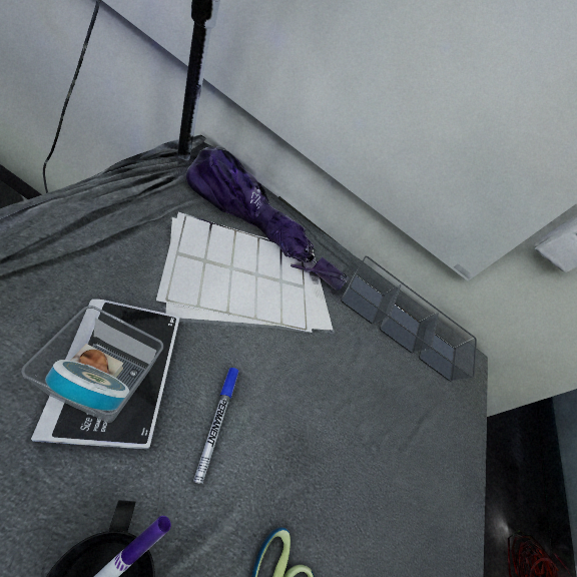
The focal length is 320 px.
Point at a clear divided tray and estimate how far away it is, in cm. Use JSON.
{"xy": [420, 334], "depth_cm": 74.1}
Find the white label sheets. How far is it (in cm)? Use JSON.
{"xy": [215, 253], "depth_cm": 61.4}
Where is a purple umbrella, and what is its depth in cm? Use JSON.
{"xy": [207, 172], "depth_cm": 63.0}
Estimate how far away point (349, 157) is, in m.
0.65
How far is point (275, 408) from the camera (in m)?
0.51
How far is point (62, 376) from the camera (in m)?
0.31
